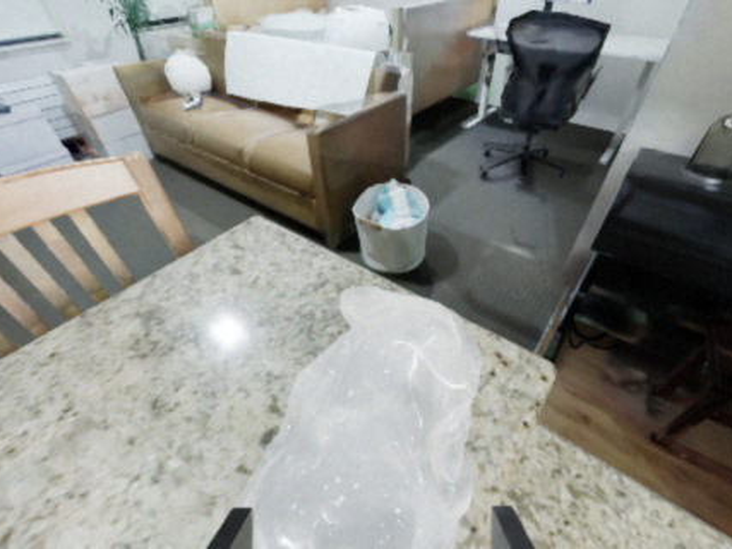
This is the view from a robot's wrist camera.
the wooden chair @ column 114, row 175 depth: 57 cm
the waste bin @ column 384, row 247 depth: 172 cm
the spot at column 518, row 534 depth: 11 cm
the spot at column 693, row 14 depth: 99 cm
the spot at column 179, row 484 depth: 31 cm
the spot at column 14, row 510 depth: 30 cm
